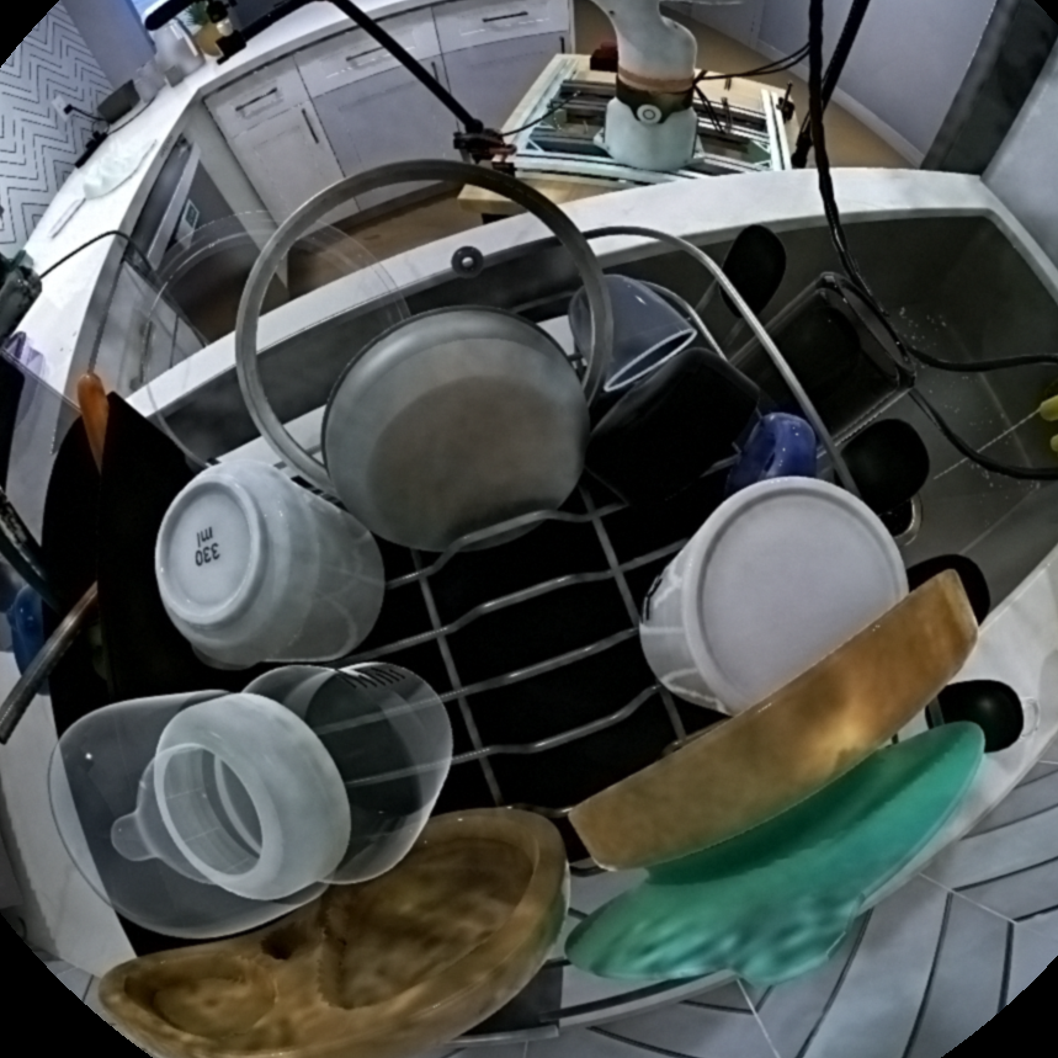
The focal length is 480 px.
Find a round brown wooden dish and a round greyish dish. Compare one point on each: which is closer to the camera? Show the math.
Round brown wooden dish: at (711, 806), depth ≈ 7.2 cm
Round greyish dish: at (476, 435), depth ≈ 17.9 cm
Depths: 7.2 < 17.9
Answer: round brown wooden dish
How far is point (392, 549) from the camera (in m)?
0.286
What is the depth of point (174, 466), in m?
0.196
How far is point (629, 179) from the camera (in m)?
0.636
